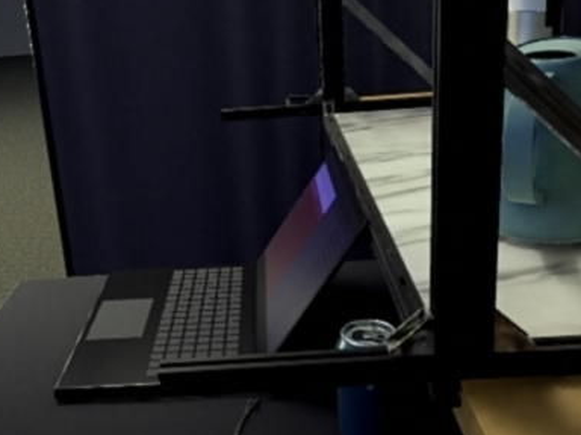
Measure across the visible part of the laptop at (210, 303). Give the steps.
Real size ≈ 42.7 cm
Opposite edges: (54, 392), (367, 214)
Apparent size = √((367 - 54)² + (392 - 214)²) = 360 px
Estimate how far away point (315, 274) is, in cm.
88.1
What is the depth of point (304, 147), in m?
2.049
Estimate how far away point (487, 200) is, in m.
0.480
